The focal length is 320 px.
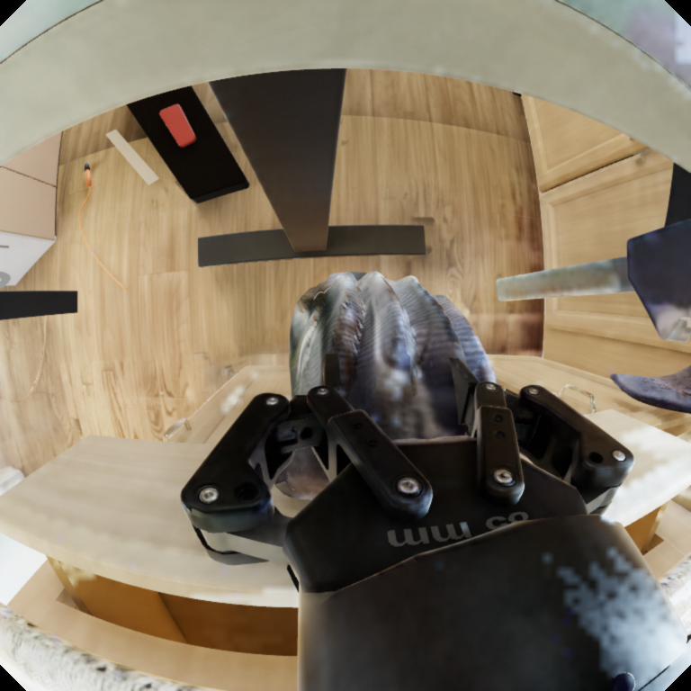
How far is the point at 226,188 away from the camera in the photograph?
0.807 meters

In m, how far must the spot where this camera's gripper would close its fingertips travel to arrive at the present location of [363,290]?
0.111

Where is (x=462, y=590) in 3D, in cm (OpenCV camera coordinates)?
(1.5, 3.1, 3.0)

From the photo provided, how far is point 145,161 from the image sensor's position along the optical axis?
811mm

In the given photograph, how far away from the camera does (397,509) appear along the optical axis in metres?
0.066

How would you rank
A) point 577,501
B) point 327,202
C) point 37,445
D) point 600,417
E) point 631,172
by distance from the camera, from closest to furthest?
point 577,501 < point 600,417 < point 327,202 < point 631,172 < point 37,445

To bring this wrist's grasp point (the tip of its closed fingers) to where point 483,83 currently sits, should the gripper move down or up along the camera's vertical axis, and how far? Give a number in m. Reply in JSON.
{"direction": "up", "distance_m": 0.046}

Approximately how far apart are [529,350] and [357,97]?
1.025 metres

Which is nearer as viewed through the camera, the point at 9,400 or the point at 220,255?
the point at 220,255

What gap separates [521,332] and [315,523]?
43.22 inches

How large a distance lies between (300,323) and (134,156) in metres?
1.076

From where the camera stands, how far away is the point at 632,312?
0.523 m

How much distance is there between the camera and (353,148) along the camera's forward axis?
863 mm

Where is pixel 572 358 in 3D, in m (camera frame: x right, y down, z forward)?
(0.634, 0.036, 0.751)

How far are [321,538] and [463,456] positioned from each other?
0.048 m

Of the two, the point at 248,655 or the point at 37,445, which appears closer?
the point at 248,655

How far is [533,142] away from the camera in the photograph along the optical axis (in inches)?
30.27

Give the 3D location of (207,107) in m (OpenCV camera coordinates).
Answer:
(-0.457, -0.788, 0.803)

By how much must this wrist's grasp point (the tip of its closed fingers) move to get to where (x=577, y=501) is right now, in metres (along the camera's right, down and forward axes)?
(0.040, 0.031, -0.106)

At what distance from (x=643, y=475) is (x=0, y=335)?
1.823 meters

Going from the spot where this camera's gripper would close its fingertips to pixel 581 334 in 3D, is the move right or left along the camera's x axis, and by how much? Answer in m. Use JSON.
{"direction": "right", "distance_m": 0.612}

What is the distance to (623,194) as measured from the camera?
0.492 m

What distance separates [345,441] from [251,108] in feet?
0.667

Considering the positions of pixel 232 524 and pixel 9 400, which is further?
pixel 9 400

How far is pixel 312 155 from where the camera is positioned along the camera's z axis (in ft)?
0.813

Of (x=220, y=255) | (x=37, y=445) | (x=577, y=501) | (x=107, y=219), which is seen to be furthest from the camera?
(x=37, y=445)

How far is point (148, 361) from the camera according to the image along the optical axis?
90.6 cm
